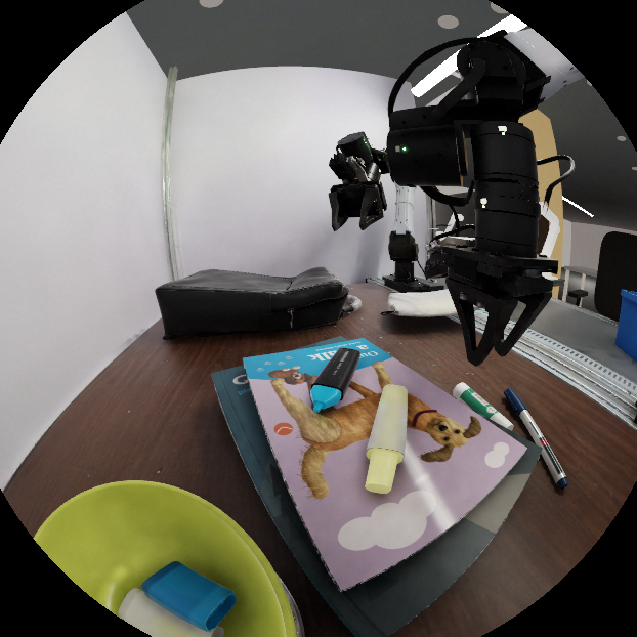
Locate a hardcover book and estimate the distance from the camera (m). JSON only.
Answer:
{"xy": [449, 552], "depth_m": 0.071}

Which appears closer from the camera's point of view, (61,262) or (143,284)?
(61,262)

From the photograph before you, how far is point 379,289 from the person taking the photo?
77.8cm

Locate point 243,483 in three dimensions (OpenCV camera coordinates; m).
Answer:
(-0.059, 0.131, 0.160)

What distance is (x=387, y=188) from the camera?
86.2 centimetres

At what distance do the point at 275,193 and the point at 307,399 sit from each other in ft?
2.638

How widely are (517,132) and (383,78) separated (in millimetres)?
1094

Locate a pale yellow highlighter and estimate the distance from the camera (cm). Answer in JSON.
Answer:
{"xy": [395, 433], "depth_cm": 13.7}

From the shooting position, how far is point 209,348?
16.25 inches

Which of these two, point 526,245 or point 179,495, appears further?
point 526,245

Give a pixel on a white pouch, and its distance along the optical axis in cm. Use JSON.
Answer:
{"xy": [405, 308], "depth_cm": 42.5}

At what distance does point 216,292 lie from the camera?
419 mm

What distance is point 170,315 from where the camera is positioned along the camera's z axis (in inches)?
16.74

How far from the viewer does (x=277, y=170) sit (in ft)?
2.525

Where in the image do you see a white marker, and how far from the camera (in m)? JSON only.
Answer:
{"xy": [535, 433], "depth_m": 0.151}

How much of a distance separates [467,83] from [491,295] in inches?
6.07

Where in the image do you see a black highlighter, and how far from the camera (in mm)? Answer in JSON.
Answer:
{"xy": [328, 393], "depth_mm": 182}

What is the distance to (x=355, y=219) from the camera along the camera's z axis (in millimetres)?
879

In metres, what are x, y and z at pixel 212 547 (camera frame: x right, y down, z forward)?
(-0.047, 0.103, 0.070)

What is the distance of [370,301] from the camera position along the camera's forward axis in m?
0.645

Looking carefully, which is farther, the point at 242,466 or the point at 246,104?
the point at 246,104

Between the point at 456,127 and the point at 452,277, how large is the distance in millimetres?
126

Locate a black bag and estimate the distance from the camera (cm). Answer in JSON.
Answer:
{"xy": [283, 296], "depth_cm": 41.8}
